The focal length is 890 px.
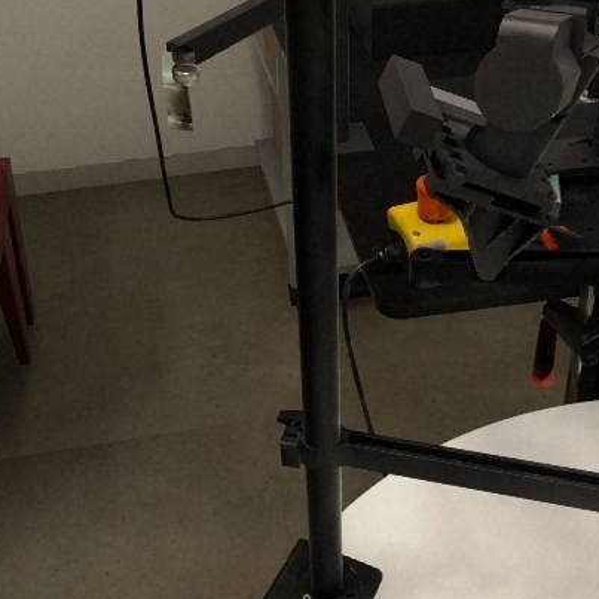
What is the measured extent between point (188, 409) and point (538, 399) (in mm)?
760

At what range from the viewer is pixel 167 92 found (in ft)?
2.599

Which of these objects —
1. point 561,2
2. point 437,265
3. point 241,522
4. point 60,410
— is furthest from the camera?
point 60,410

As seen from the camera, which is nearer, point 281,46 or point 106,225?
point 281,46

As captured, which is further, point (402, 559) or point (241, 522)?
point (241, 522)

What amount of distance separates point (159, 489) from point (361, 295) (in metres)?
0.706

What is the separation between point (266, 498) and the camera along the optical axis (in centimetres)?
175.3

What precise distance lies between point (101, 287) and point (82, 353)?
258 mm

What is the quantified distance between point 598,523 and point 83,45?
81.78 inches

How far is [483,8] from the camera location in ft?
4.476

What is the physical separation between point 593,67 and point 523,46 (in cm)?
8.9

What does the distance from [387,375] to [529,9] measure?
1.478 m

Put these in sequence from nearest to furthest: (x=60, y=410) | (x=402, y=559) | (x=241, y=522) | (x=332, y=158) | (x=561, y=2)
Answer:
(x=332, y=158), (x=561, y=2), (x=402, y=559), (x=241, y=522), (x=60, y=410)

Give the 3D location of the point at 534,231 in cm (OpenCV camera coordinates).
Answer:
(18.2, -5.3, 69.6)

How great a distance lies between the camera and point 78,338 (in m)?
2.160

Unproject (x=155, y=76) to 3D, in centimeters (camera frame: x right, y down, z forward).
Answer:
(-41.9, -64.8, 256.2)

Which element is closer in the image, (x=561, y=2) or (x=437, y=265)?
(x=561, y=2)

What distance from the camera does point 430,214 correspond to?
90.5 centimetres

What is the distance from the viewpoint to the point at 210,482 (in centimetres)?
179.1

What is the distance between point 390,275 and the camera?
943 mm

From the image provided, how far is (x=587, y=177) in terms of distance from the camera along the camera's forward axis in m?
1.035

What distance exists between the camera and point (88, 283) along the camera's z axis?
92.00 inches

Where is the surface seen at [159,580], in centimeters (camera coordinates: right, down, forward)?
(-25.2, 50.6, 161.6)
